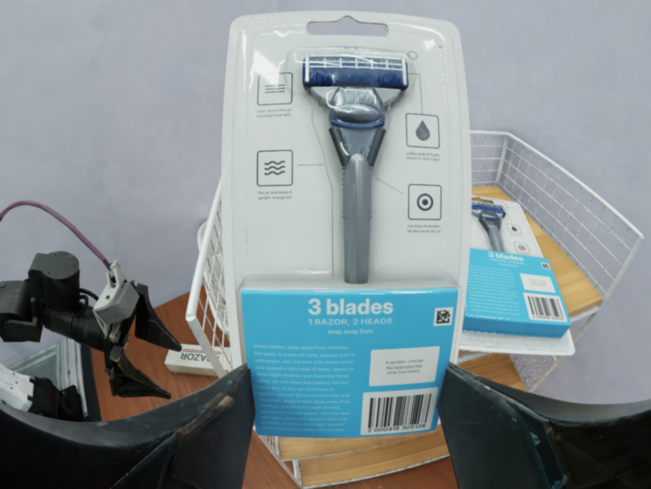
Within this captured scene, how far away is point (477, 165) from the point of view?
36.2 centimetres

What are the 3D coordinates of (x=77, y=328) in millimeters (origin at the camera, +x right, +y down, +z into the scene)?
(-328, 110, 309)

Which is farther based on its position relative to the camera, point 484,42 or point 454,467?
point 484,42

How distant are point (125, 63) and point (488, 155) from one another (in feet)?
2.131

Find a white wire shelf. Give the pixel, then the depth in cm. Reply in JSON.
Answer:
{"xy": [616, 213], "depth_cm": 17.0}

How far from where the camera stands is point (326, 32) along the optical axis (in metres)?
0.474

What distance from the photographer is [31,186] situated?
436 mm

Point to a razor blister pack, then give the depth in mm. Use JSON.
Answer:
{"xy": [337, 243], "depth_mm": 110}

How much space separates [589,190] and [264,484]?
608 mm

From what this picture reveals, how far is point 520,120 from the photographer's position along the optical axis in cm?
28.4

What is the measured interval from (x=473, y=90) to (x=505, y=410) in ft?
1.201

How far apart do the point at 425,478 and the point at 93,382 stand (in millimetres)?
744

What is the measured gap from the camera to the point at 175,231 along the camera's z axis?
716 mm

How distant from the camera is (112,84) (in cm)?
45.3

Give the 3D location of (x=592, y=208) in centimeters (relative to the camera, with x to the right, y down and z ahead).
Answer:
(28.8, -3.9, 24.7)

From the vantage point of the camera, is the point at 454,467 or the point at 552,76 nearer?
the point at 454,467

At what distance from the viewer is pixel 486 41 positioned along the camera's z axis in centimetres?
26.9

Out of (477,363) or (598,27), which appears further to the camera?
(477,363)

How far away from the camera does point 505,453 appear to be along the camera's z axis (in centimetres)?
6.1
